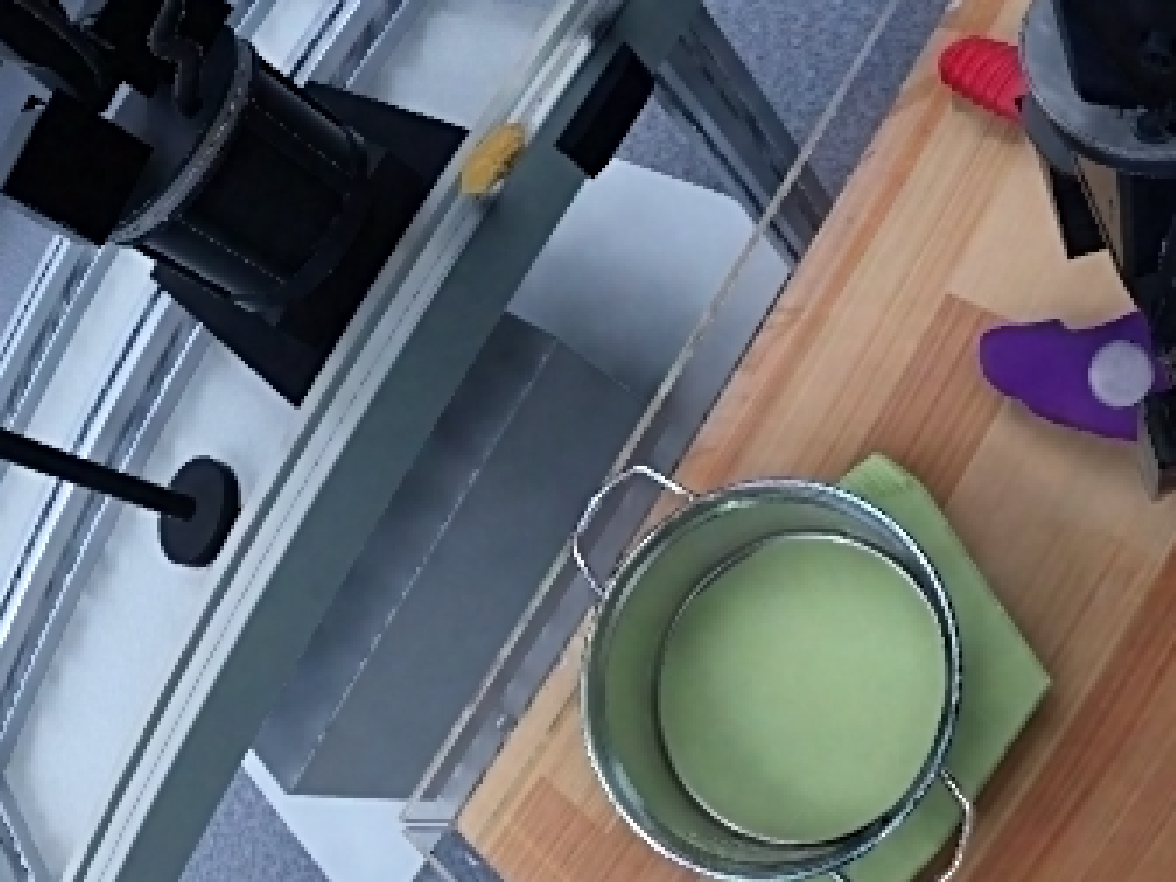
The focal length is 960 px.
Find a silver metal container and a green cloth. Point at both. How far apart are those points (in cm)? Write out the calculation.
Silver metal container: at (722, 523), depth ~ 23.9 cm
Green cloth: at (799, 719), depth ~ 23.2 cm
Offset across the image ~ 5.3 cm
Depth offset = 23.9 - 23.2 = 0.7 cm
Straight-line distance = sqrt(offset across the image**2 + depth offset**2) = sqrt(5.3**2 + 0.7**2) = 5.3 cm
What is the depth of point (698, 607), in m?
0.257
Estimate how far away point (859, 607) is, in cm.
23.3
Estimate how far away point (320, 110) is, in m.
0.374
